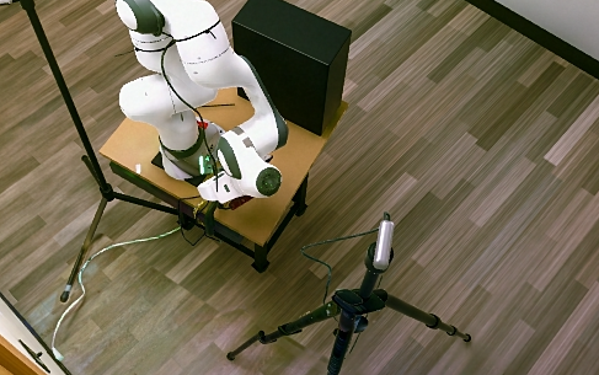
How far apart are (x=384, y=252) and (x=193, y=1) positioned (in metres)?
0.643

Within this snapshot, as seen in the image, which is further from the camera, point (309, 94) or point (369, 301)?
point (309, 94)

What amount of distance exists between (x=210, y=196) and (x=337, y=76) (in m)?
0.518

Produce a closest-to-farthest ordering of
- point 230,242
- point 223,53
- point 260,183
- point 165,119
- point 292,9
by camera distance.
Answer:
point 223,53 → point 260,183 → point 165,119 → point 292,9 → point 230,242

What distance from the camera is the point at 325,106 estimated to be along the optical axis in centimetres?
182.2

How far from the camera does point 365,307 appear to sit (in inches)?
52.00

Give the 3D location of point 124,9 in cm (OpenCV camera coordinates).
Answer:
(-35.6, -36.4, 125.8)

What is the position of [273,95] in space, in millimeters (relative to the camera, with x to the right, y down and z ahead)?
(-79, -281, 1904)

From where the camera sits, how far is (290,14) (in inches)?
68.53

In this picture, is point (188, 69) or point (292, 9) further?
point (292, 9)

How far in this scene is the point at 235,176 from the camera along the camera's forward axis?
58.23 inches

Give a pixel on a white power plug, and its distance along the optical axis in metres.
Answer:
(58, 357), 2.199 metres

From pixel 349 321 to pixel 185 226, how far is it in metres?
1.368

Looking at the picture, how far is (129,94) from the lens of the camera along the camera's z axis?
1.538 meters

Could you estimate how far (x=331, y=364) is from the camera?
1.460 m

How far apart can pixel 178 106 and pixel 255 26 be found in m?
0.331

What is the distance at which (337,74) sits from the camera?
5.862 feet

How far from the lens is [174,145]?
1722mm
